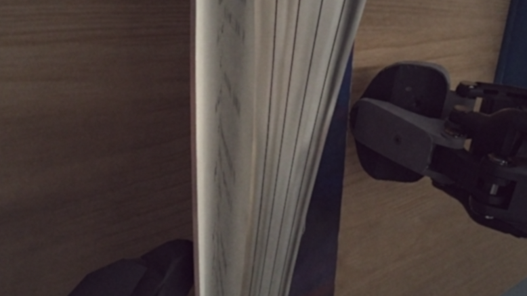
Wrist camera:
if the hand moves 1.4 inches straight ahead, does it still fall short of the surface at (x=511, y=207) yes
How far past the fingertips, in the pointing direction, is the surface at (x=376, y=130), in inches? Still 4.1 inches.
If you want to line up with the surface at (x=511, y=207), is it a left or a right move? From what I can see, right.
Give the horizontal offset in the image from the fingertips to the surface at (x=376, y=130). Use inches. Best guess: 2.7 inches to the right.
